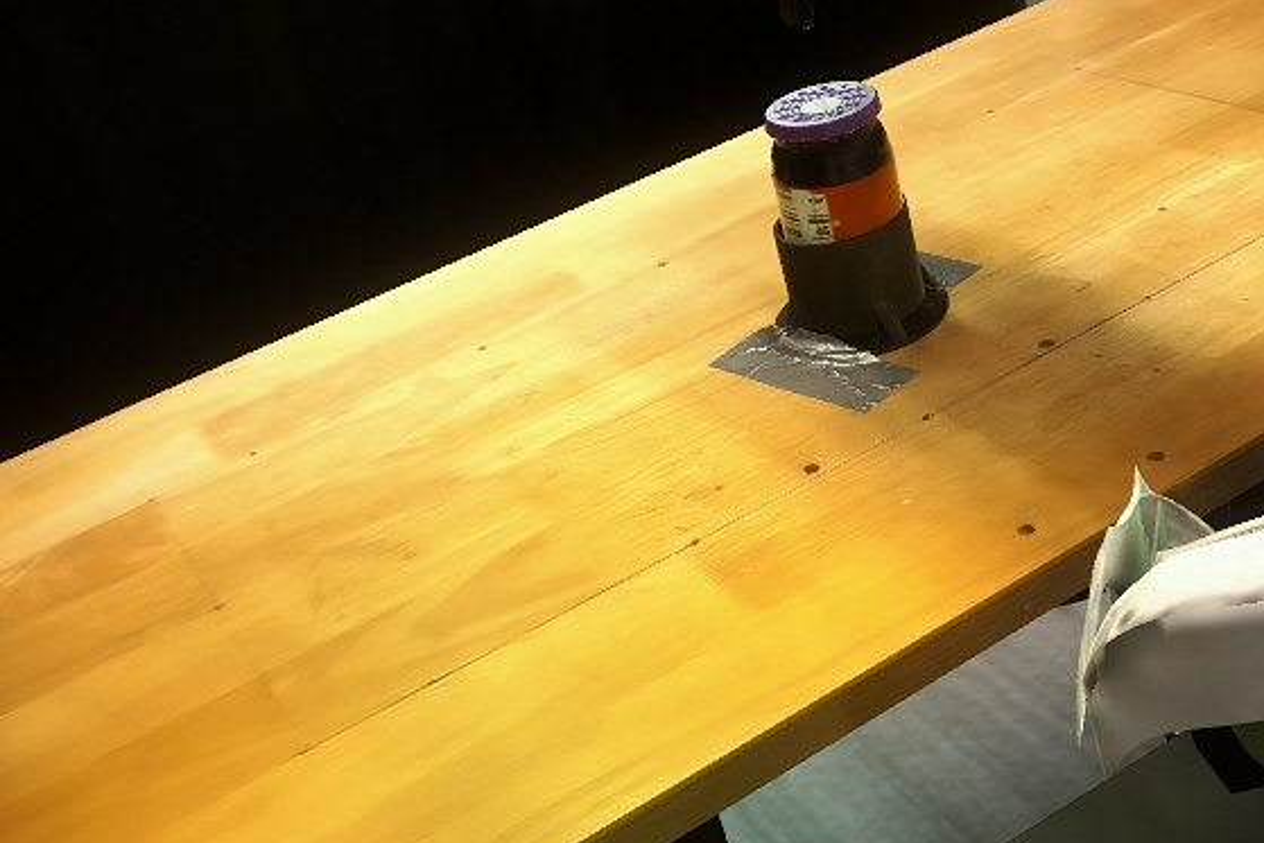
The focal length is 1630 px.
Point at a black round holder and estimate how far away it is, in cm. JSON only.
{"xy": [828, 351], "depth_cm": 94.5}
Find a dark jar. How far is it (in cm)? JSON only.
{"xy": [853, 175], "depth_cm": 90.2}
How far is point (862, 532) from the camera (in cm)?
79.3
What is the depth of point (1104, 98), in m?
1.19
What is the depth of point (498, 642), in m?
0.78
